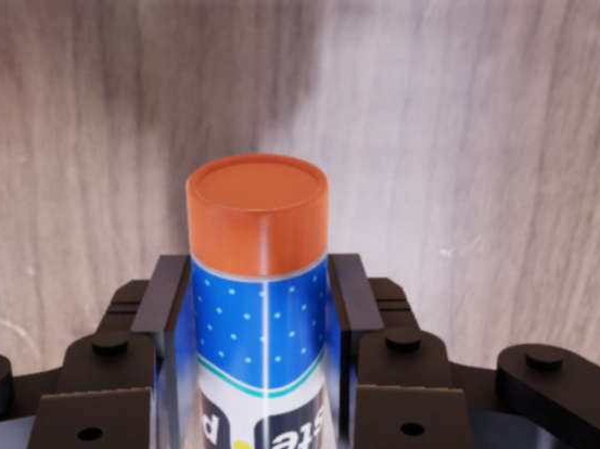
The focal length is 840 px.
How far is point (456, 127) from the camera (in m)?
0.212
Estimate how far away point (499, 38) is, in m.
0.202
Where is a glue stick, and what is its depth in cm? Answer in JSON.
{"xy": [267, 395], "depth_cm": 14.7}
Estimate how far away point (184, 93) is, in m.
0.204
